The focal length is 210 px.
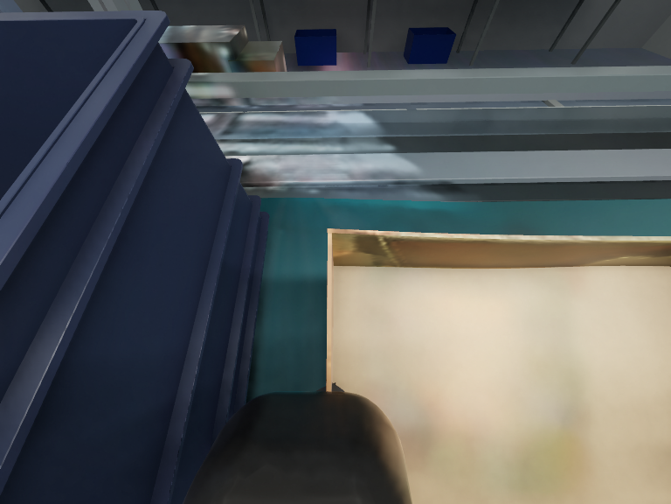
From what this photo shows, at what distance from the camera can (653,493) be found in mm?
175

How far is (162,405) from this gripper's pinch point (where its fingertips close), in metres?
0.128

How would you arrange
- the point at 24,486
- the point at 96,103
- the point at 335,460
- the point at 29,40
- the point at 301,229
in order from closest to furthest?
the point at 335,460 < the point at 24,486 < the point at 96,103 < the point at 29,40 < the point at 301,229

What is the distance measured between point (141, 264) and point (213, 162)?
0.460 feet

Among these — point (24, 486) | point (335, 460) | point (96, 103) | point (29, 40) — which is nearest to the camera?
point (335, 460)

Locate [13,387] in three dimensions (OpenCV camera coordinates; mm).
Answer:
(-130, 55, 86)

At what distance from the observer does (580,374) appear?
19.9cm

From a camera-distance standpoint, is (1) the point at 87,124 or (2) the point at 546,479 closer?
(1) the point at 87,124

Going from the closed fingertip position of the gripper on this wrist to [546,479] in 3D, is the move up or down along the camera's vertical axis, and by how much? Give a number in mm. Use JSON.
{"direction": "down", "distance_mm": 87}

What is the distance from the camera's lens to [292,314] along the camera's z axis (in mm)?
359

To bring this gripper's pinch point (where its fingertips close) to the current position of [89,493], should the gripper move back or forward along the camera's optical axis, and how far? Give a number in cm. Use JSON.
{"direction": "back", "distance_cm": 4.7}

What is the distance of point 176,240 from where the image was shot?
0.179m

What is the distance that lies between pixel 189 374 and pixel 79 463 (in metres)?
0.073

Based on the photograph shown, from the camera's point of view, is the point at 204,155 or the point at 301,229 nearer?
the point at 204,155

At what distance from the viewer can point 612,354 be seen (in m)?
0.204

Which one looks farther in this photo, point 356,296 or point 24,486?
point 356,296

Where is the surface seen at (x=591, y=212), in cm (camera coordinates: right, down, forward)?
(53.0, -8.2, 44.0)

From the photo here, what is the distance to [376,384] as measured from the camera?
0.198 metres

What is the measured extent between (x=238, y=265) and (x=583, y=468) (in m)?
0.397

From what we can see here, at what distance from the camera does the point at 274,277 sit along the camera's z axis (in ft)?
1.266

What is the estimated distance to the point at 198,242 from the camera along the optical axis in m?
0.208

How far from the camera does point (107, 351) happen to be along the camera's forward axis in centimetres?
12.4

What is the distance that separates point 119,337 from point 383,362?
0.199m

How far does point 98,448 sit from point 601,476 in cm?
36.8

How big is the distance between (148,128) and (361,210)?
1.144 ft

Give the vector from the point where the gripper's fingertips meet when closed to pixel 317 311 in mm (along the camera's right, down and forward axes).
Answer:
(-27, -2, 200)

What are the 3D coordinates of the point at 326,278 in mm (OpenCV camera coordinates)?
(-17, 48, 385)
